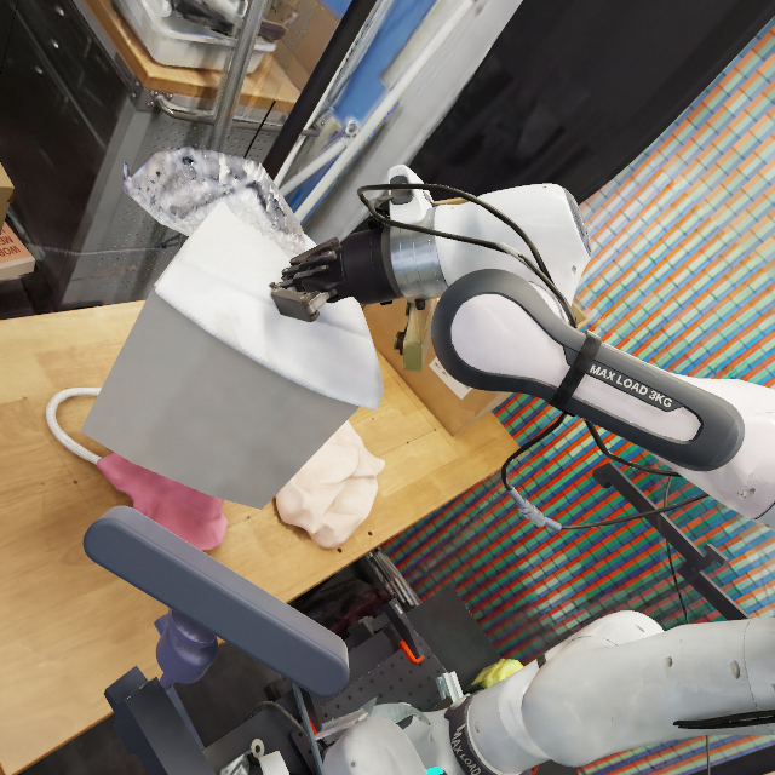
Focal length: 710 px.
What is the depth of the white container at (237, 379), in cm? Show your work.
True size ≈ 40.1 cm
Edge pixels: (218, 497), (270, 178)
Apparent size = sqrt((270 - 218)^2 + (497 - 178)^2) = 323 px
Depth = focal length * true size / apparent size = 710 * 40.1 / 323 = 88.1 cm
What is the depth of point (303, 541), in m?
1.14
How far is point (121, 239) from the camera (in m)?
2.04
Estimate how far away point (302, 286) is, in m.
0.74
